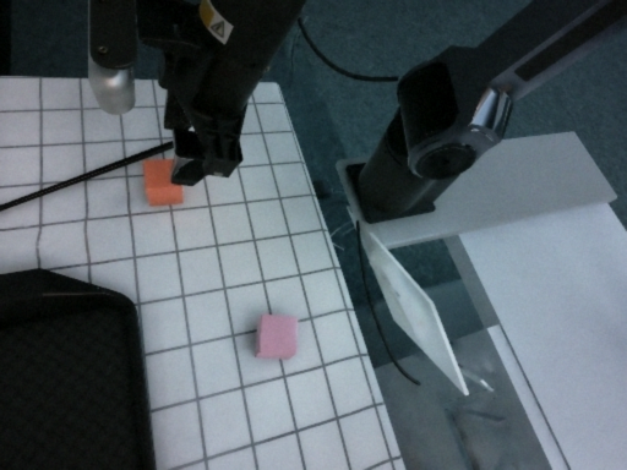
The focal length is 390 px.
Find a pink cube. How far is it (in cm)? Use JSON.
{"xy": [273, 337], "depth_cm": 35.0}
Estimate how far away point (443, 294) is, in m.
0.908
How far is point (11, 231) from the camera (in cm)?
36.7
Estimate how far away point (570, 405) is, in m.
0.432
